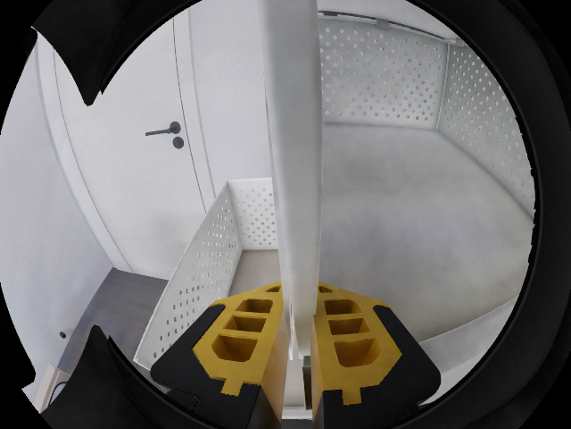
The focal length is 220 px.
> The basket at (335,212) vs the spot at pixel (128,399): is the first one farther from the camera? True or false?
true
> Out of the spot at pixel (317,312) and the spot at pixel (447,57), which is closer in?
the spot at pixel (317,312)
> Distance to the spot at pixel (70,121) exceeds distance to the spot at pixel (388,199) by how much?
49.3 cm
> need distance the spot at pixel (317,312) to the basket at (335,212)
13.2 cm
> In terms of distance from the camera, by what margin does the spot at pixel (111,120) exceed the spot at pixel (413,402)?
67.8 cm
